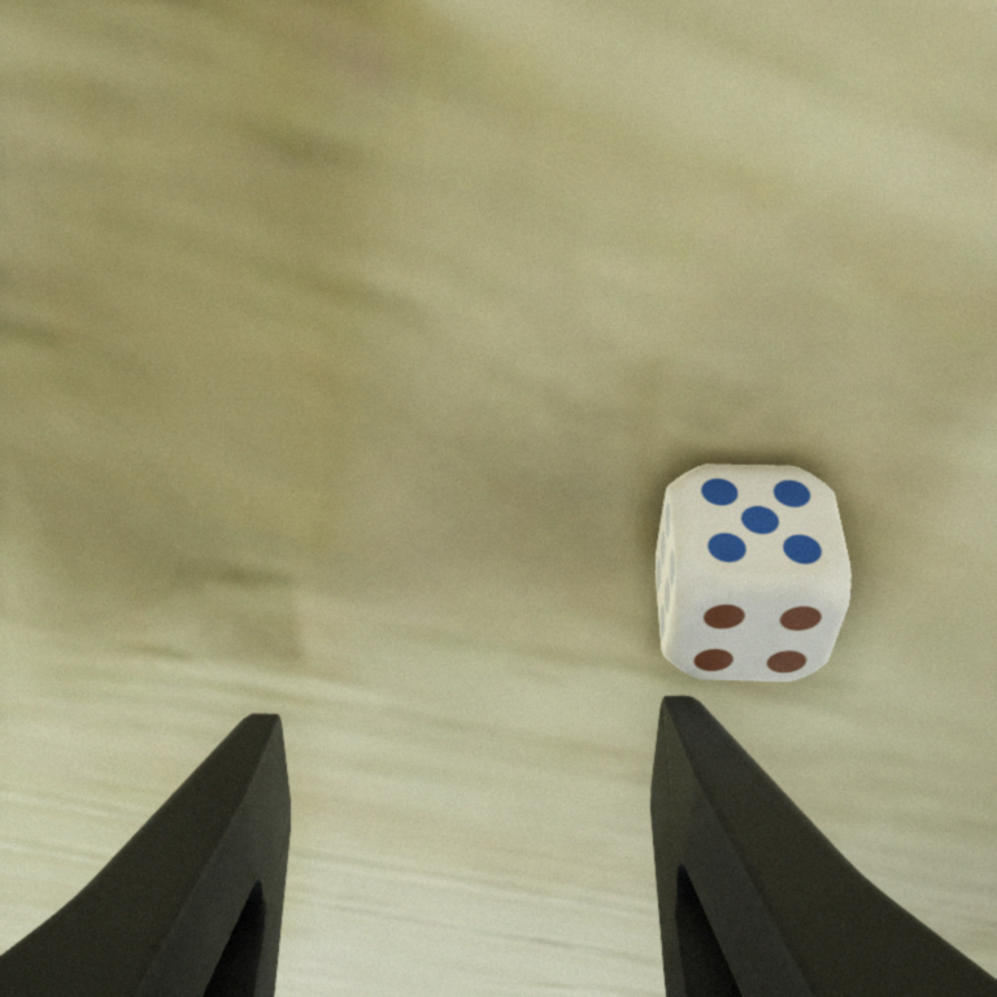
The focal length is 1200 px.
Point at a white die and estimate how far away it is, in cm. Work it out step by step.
Pixel: (743, 551)
Opposite edges: (751, 680), (755, 464)
Apparent span = √((755 − 751)² + (680 − 464)²) = 216 px
Physical span ≈ 1.8 cm
Distance = focal length × physical span / apparent span = 1200 × 1.8 / 216 = 10.0 cm
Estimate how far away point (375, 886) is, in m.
0.168
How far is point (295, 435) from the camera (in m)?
0.101
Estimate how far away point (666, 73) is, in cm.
7.6
